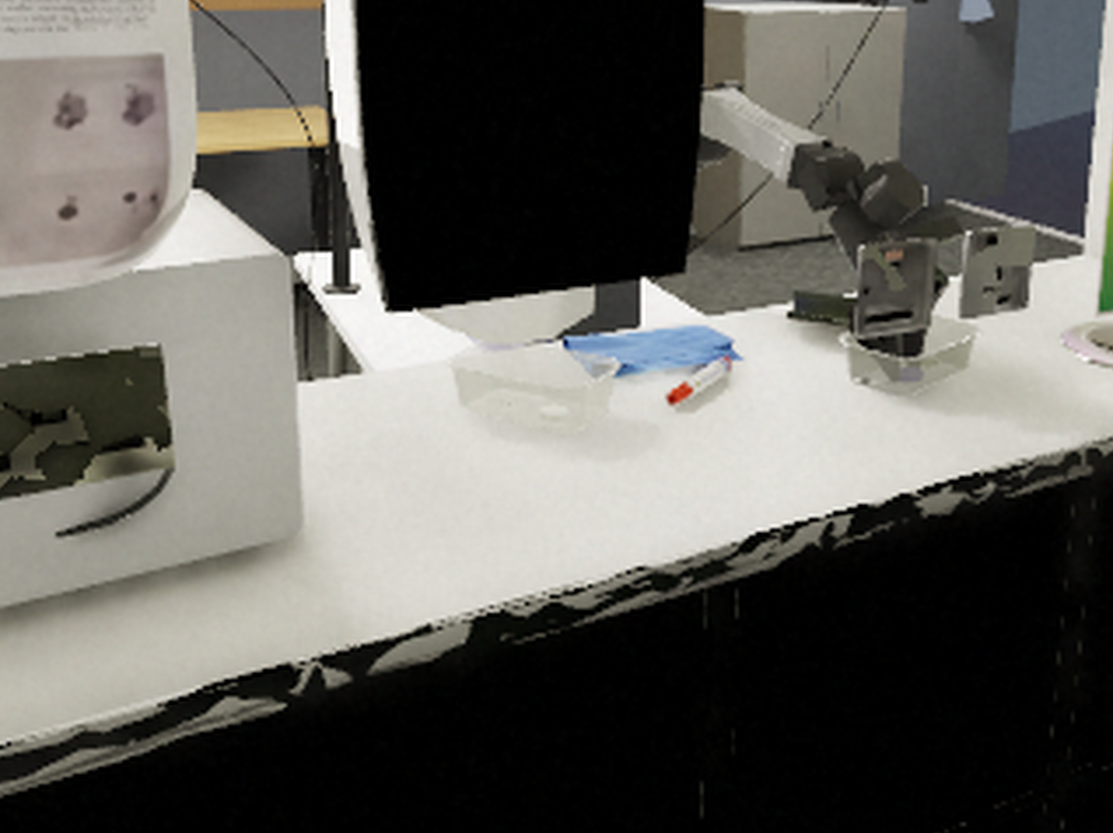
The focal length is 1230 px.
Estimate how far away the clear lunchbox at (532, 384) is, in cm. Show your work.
Actual size ≈ 17.1 cm
Edges: (451, 369), (608, 399)
Apparent size = √((608 − 451)² + (399 − 369)²) = 160 px
Depth = focal length × actual size ÷ apparent size = 1230 × 17.1 ÷ 160 = 131.5 cm
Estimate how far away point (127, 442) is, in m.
0.780
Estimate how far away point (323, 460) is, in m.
1.210
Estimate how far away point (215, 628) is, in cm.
91.6
